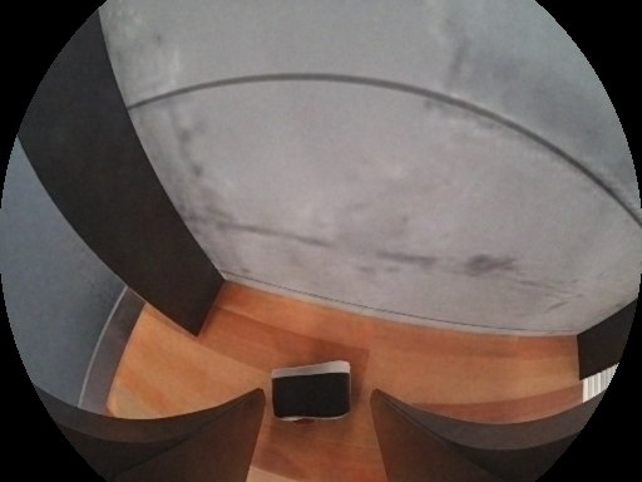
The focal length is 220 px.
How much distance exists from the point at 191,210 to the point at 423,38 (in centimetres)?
9.6

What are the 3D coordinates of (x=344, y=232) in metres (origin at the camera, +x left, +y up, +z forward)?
(-0.007, 0.003, 0.071)

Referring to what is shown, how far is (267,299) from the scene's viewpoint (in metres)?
0.134

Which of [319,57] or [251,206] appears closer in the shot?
[319,57]

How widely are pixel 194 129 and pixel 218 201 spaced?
0.029 meters

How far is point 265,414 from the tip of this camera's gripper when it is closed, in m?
0.034

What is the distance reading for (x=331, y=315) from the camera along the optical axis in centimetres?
12.8

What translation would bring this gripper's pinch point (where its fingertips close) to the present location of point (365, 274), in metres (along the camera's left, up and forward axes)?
(-0.020, 0.063, -0.002)

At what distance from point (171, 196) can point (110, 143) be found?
1.44 inches

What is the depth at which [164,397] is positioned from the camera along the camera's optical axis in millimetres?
90

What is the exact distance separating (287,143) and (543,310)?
14.7cm

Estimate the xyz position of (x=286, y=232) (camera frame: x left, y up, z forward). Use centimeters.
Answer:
(1.2, 0.3, 7.9)

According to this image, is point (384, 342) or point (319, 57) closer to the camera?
point (319, 57)

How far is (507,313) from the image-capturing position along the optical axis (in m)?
0.084

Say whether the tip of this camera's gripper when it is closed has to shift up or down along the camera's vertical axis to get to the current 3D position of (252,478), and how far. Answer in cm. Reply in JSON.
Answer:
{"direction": "down", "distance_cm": 5.3}

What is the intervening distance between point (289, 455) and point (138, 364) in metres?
0.114

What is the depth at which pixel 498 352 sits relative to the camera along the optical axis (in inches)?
4.10

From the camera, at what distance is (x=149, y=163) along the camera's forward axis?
0.064m

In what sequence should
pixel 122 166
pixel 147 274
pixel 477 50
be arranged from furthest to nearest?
1. pixel 147 274
2. pixel 122 166
3. pixel 477 50

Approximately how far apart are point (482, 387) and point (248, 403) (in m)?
0.135

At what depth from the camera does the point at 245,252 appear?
10.1cm

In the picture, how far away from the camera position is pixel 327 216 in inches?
2.63

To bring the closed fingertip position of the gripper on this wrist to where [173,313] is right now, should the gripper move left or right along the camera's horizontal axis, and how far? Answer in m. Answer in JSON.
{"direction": "left", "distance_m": 0.076}

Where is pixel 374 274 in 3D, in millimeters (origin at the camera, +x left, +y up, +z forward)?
(-21, -13, 87)

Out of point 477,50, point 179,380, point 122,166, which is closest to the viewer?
point 477,50

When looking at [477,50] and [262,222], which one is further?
[262,222]

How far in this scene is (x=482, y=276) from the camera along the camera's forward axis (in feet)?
0.224
